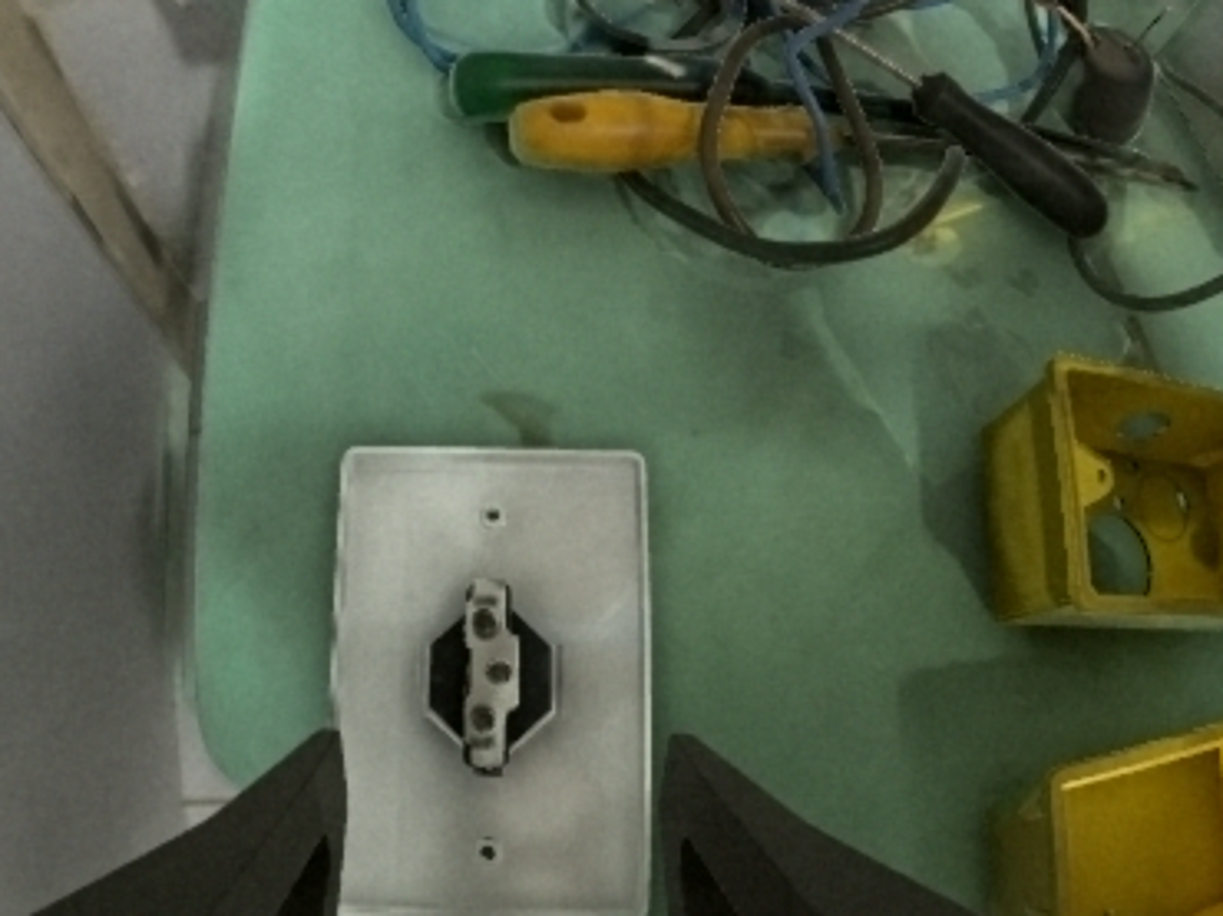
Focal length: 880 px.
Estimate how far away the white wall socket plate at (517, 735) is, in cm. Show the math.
True size ≈ 7.8 cm
Opposite edges: (330, 684), (650, 684)
Size in the image = 650 - 330 = 320 px
Depth = focal length · true size / size in the image = 880 · 7.8 / 320 = 21.4 cm
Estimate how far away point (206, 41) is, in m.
0.653
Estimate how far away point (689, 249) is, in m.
0.244
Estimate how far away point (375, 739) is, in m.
0.209
